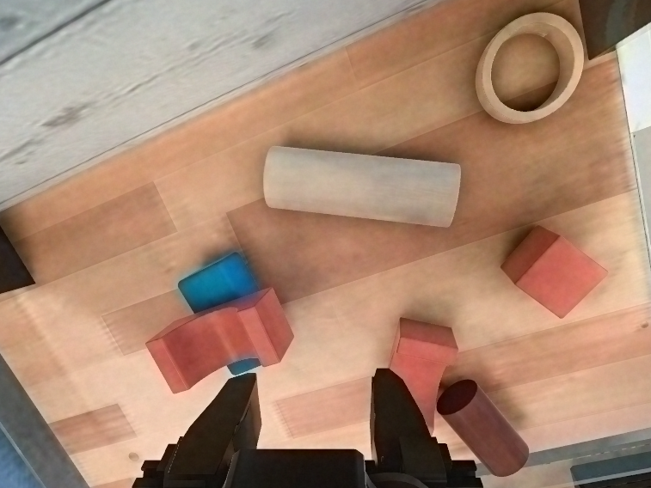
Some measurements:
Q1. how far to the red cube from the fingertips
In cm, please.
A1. ~11.6 centimeters

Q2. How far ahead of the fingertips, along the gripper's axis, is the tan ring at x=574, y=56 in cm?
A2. ~7.4 centimeters

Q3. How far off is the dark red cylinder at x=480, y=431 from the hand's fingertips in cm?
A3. ~11.2 centimeters

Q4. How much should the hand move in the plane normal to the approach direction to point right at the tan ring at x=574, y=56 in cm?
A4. right: 10.7 centimeters, then up: 11.3 centimeters

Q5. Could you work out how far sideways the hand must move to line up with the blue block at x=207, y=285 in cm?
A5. left: 5.8 centimeters

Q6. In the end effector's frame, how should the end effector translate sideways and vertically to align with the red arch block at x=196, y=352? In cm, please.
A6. left: 6.1 centimeters, then down: 1.6 centimeters

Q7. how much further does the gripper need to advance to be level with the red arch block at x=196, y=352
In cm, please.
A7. ~4.5 centimeters

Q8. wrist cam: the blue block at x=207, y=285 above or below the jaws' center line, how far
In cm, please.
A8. up: 1.1 centimeters

